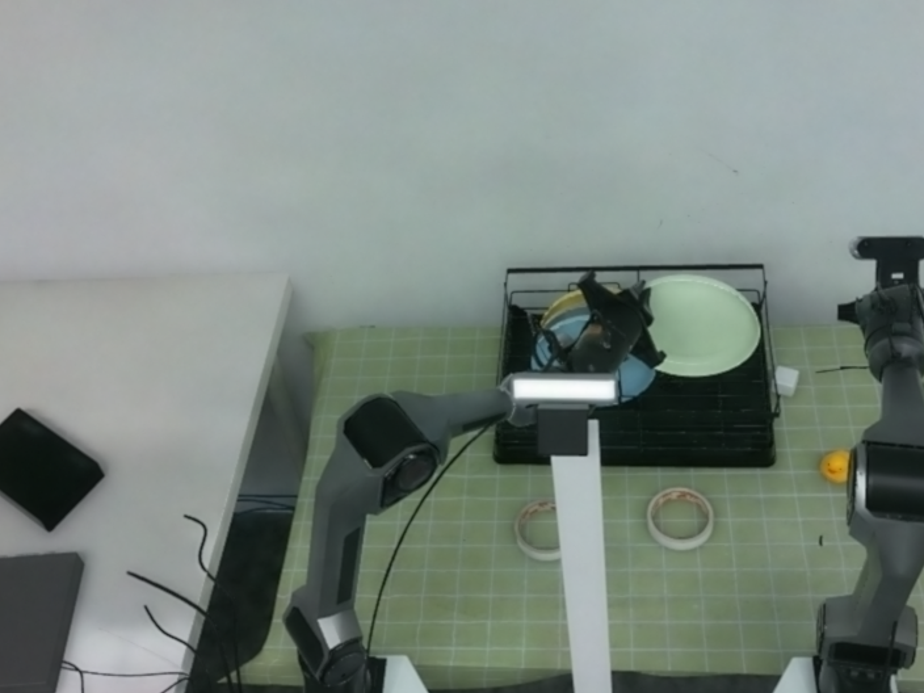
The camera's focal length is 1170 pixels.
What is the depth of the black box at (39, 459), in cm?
167.1
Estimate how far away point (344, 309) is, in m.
2.01
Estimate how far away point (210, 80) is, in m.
1.67
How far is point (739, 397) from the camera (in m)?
1.75
